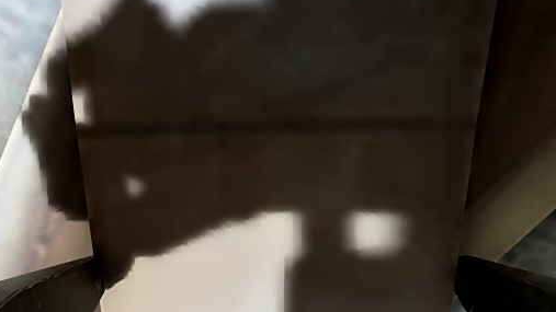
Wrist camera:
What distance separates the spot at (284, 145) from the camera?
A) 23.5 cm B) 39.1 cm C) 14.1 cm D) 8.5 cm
D
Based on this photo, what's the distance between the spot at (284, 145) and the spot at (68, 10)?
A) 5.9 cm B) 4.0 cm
B
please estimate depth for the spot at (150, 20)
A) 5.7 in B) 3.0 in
B
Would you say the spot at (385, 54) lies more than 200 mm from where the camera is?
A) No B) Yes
A
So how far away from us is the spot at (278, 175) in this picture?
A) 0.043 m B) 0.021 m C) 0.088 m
C
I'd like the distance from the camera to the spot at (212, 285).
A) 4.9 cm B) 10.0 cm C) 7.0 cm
B
